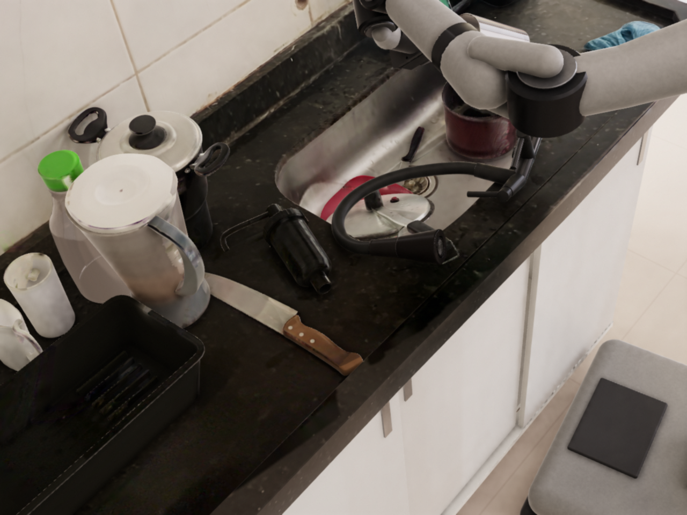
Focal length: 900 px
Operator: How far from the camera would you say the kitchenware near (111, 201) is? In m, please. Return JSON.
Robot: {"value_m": 1.13}
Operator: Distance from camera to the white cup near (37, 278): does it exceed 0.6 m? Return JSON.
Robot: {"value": true}
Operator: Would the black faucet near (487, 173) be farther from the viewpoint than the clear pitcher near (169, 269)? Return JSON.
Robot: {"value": true}
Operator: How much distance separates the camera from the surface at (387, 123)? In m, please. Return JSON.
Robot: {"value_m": 1.71}
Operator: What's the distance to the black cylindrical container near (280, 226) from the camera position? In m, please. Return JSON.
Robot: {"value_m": 1.31}
